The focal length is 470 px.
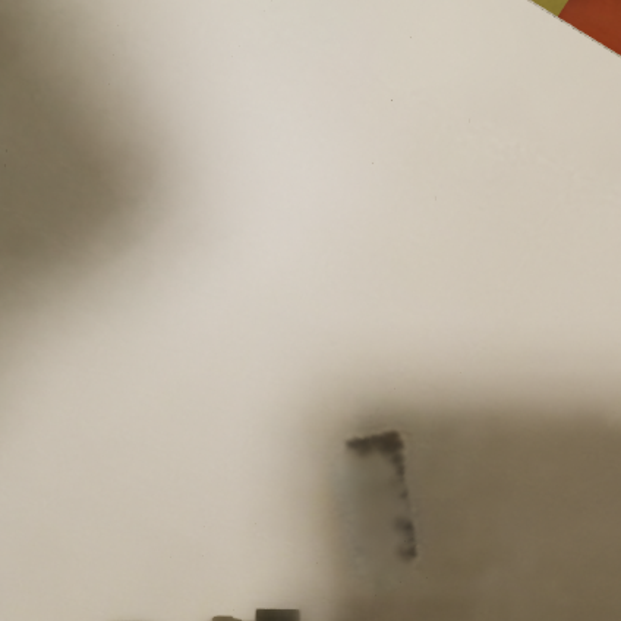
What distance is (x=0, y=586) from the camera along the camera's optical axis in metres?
0.089

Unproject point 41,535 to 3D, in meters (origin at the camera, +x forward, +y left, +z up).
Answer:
(0.088, 0.055, -0.046)

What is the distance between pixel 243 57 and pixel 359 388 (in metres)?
0.058

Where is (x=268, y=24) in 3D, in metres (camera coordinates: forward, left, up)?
(0.075, 0.007, 0.043)

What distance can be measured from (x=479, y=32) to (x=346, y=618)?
11.2 cm

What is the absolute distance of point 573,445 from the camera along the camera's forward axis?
0.096 metres

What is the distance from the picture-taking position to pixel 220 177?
0.078 meters

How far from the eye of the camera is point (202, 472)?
0.291ft

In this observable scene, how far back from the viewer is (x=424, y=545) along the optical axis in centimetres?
9.7

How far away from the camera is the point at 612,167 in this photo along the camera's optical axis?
0.085m

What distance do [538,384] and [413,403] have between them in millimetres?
23

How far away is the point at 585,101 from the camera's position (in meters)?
0.083

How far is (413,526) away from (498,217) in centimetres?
6.1

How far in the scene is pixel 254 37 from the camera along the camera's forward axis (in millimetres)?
75

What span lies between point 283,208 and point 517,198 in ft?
0.127

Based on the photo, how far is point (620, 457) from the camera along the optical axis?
3.84 inches

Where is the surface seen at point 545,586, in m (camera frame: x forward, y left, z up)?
(0.103, -0.049, -0.059)

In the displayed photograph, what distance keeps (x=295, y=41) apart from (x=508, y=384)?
0.069 metres
